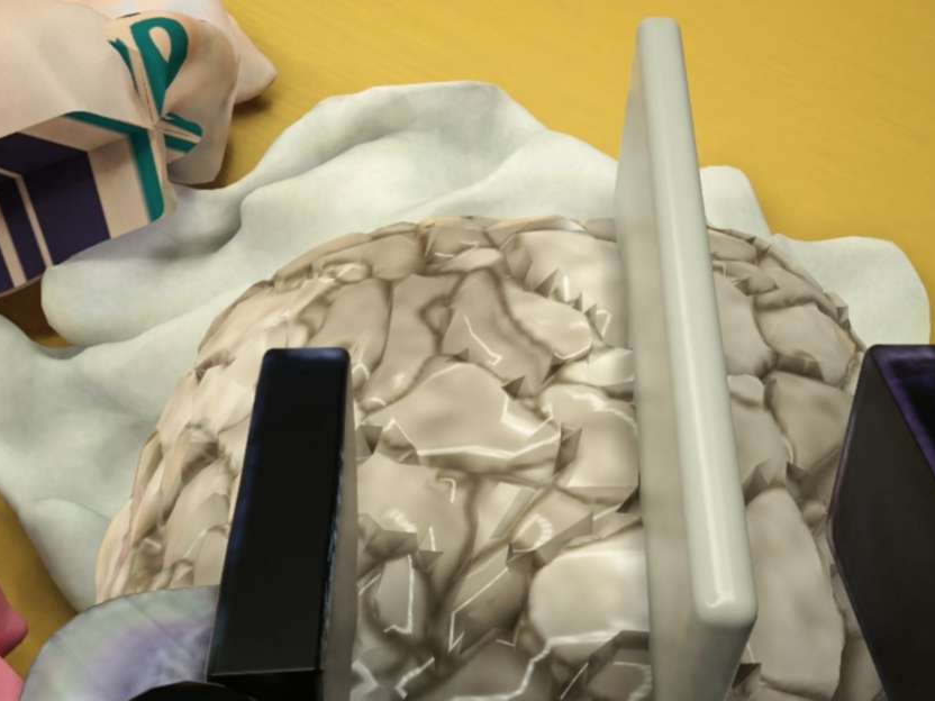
1. 20 cm forward along the gripper axis — would that still leave it short of pixel column 772, row 205? Return a boolean.
True
2. With respect to the gripper, is pixel column 772, row 205 located on the left or on the right?
right
3. How much do the fingers need to go left or right to get in line with pixel column 761, row 630, in cm?
right by 2.3
4. How far ahead of your fingertips is pixel column 761, row 630, counting only the way the gripper faces, in cm? Leave out the unit.
1.2
